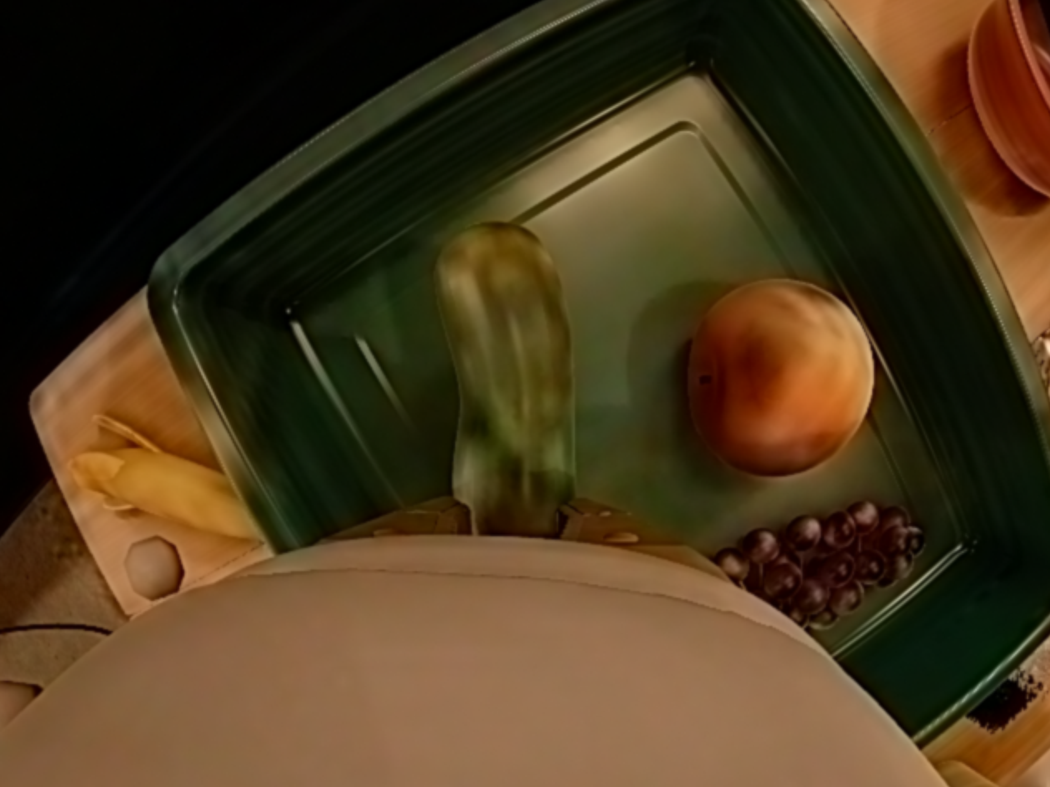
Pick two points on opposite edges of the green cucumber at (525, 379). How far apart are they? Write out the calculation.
Physical size: about 3.1 cm
Edge pixels: (458, 385), (572, 375)
Size in the image = sqrt((572 - 458)^2 + (385 - 375)^2) = 114 px
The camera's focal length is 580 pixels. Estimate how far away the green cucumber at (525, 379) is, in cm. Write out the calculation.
Distance from the camera = focal length * physical size / size in the image = 580 * 3.1 / 114 = 15.8 cm
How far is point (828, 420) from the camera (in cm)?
17.0
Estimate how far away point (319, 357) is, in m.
0.248
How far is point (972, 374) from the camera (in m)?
0.193
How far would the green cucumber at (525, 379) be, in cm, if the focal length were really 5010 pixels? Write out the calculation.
Distance from the camera = focal length * physical size / size in the image = 5010 * 3.1 / 114 = 136.2 cm
